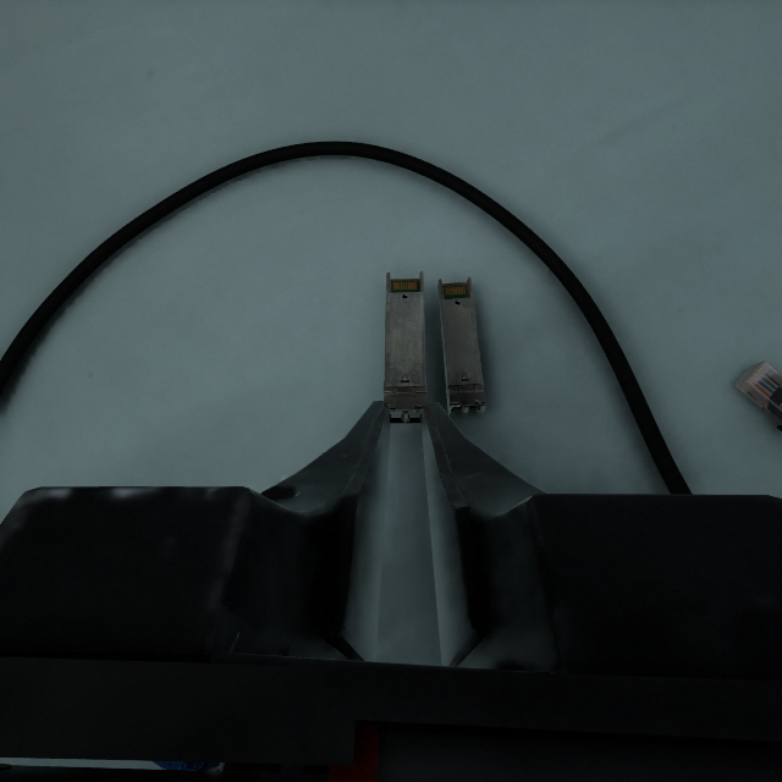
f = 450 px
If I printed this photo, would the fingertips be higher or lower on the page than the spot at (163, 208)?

Lower

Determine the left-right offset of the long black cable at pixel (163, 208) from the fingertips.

Left: 11.1 centimetres

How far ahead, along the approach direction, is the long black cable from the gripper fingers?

10.5 centimetres

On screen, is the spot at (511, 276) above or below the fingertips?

Above

